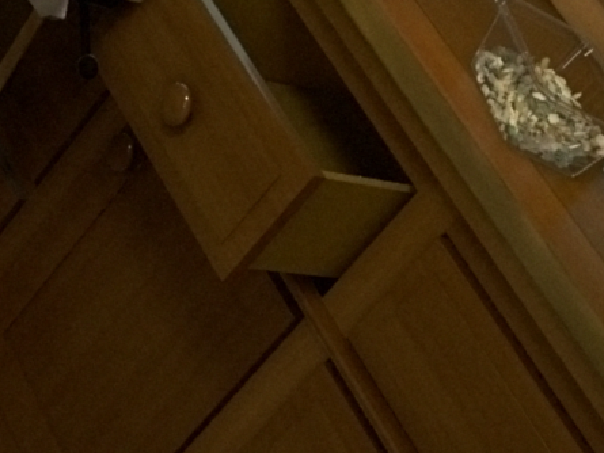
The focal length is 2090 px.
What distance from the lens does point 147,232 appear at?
2.321 meters

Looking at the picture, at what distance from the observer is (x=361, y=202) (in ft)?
6.775

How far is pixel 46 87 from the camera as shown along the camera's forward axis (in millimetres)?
2440

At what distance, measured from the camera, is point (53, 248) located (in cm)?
241.7

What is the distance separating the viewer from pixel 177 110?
205.7cm

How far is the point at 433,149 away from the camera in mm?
2024

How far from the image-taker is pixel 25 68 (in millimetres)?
2470

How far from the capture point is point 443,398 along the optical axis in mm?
2012

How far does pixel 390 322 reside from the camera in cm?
206.4
